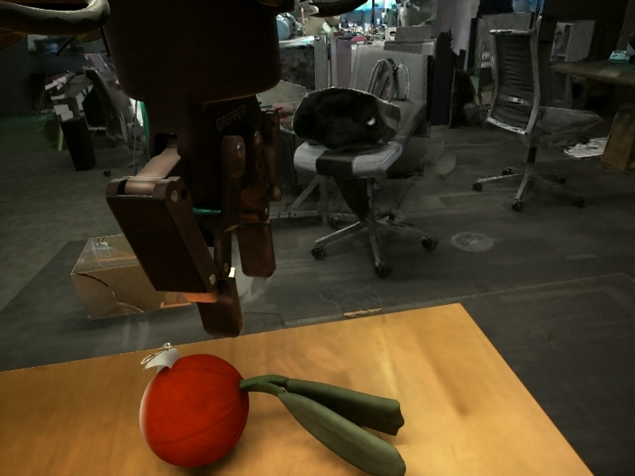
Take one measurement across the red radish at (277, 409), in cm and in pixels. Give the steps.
True size ~ 17.9 cm
Opposite edges: (140, 403), (401, 415)
Size in the image = sqrt((401 - 140)**2 + (415 - 403)**2) = 261 px
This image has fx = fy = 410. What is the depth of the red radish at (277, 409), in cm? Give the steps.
Distance = focal length * true size / size in the image = 410 * 17.9 / 261 = 28.1 cm
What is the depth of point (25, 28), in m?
0.086
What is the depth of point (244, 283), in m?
2.117
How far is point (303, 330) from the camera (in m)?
0.440
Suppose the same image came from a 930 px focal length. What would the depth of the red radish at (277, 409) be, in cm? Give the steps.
Distance = focal length * true size / size in the image = 930 * 17.9 / 261 = 63.8 cm
